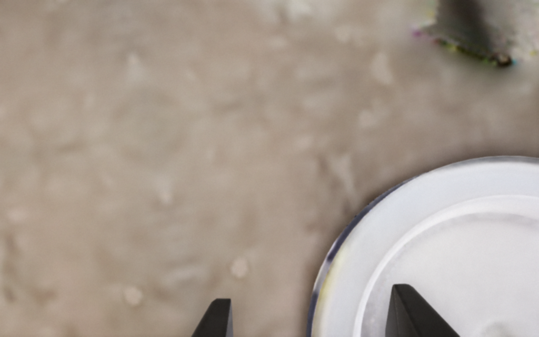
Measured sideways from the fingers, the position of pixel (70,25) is 0.052 m left.
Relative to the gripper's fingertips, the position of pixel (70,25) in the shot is higher.
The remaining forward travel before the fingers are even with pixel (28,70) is 0.049 m.
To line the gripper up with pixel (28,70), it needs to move 0.062 m left.
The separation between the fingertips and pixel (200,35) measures 0.067 m.
